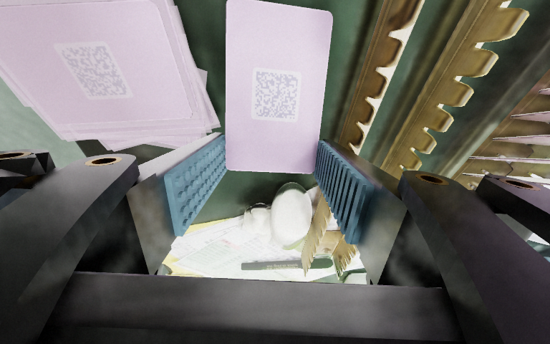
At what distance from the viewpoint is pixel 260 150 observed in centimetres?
10.4

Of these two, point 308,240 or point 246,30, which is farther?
point 308,240

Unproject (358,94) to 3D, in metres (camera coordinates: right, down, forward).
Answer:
(0.049, -0.045, 0.104)

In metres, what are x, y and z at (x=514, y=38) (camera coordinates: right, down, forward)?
(0.149, -0.083, 0.111)

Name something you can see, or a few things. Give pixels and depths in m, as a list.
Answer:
- wooden slotted rack (493, 26): 0.077 m
- purple card (291, 94): 0.098 m
- dark marker (265, 266): 0.267 m

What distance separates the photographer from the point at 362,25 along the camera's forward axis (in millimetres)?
104

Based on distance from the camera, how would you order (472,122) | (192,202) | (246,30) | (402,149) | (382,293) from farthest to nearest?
(472,122)
(402,149)
(246,30)
(192,202)
(382,293)

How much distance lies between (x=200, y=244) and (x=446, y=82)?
281mm

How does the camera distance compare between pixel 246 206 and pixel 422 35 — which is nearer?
pixel 422 35

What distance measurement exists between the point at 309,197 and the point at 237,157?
11.2cm

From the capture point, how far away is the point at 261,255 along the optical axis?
0.265 metres

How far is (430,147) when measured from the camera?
0.341 feet

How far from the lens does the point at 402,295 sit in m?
0.020

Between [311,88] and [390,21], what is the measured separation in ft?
0.138

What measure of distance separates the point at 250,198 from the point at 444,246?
177 mm

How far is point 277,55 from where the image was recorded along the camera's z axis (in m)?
0.093

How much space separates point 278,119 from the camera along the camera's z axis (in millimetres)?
101

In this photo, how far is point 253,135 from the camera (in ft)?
0.332
